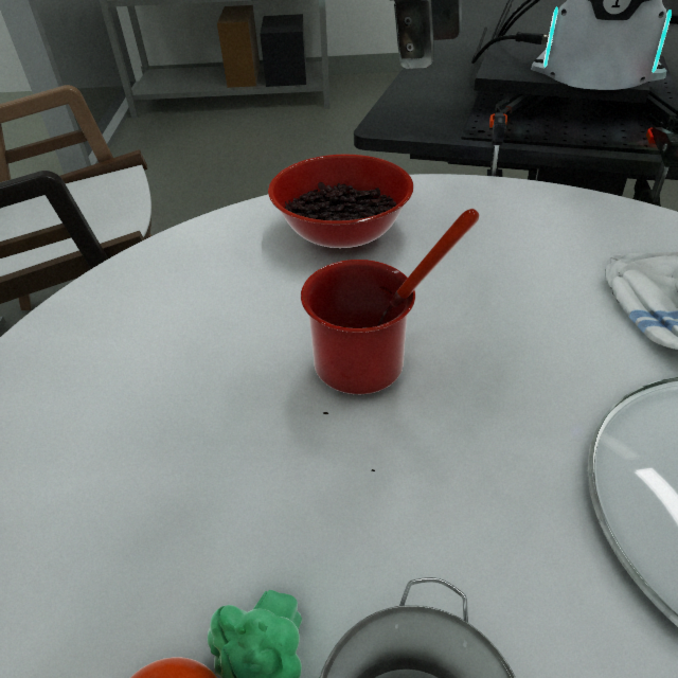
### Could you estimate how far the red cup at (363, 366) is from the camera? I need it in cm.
~45.6 cm

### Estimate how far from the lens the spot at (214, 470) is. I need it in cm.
~43.3 cm

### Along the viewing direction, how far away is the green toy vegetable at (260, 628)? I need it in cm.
~29.7 cm

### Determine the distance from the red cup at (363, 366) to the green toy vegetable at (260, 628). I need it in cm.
~21.4 cm

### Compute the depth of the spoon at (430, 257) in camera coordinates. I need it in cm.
~42.0 cm

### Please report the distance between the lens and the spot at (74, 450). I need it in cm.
~45.1 cm

